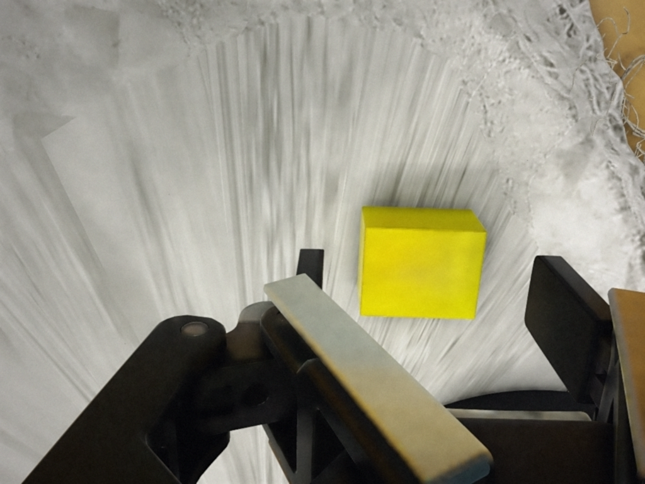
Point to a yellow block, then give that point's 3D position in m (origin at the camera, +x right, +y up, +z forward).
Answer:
(417,256), at (0.028, -0.004, 0.176)

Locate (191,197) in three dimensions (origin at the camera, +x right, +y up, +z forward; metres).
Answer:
(-0.042, 0.014, 0.192)

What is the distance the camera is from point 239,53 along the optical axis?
0.576 ft

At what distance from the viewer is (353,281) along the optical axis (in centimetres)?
20.3

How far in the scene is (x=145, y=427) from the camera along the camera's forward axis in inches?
3.48

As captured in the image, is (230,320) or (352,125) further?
(230,320)

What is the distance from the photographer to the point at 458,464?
0.072 meters

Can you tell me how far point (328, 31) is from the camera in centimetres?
17.3

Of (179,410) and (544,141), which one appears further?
(544,141)

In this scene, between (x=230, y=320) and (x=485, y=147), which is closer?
(x=485, y=147)

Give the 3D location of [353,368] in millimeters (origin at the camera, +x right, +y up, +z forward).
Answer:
(5, -19, 90)

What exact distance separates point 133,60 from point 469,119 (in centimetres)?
10.2

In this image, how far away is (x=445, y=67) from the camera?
177mm

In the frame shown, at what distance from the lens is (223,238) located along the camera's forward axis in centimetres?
19.7

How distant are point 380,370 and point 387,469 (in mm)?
17

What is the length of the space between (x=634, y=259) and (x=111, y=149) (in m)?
0.172

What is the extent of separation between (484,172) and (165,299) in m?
0.114

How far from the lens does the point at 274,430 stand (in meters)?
0.122
